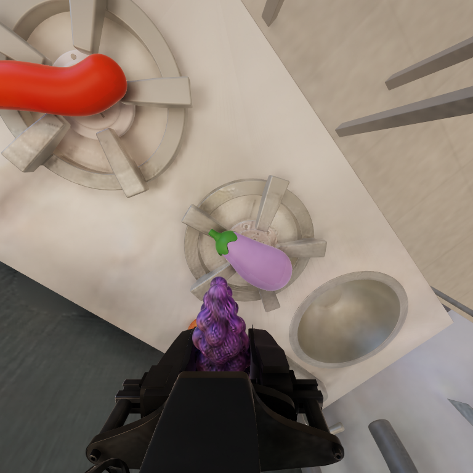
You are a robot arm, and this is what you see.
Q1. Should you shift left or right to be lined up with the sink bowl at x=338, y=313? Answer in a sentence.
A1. Horizontally, the sink bowl is offset from the gripper to the right.

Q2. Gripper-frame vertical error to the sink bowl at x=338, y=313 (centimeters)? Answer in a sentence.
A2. The up/down offset of the sink bowl at x=338, y=313 from the tool axis, in the end effector's frame, is 8.8 cm down.

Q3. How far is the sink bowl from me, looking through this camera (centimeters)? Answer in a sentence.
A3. Judging by eye, the sink bowl is 32.6 cm from the camera.

